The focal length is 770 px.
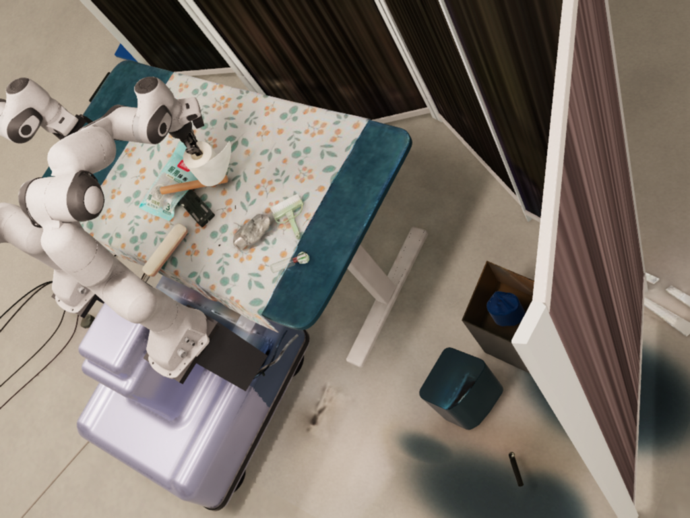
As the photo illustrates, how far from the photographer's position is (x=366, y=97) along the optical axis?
10.519 ft

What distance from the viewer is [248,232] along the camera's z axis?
2418 millimetres

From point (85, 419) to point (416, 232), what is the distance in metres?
1.431

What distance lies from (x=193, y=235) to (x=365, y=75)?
3.358ft

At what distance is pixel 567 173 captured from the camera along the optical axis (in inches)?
42.29

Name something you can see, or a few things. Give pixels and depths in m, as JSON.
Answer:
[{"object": "dark bin", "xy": [459, 384], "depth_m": 2.460}, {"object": "white toilet paper roll", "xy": [207, 162], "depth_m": 2.381}, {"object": "green brush", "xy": [281, 212], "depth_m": 2.430}]

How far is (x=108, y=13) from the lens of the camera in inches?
141.58

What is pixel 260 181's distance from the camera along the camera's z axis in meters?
2.539

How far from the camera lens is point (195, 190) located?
8.637 ft

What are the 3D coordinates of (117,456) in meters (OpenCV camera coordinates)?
(-0.808, 0.700, 2.744)

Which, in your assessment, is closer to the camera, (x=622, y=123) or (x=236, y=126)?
(x=622, y=123)

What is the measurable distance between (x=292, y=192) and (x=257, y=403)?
780mm

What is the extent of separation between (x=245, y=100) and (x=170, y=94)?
568mm

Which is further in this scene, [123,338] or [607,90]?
[123,338]

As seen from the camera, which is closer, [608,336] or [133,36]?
[608,336]

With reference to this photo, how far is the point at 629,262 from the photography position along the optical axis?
2.019 meters

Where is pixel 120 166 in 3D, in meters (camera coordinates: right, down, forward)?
(-0.820, -0.339, 2.828)

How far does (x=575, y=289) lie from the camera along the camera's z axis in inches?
45.72
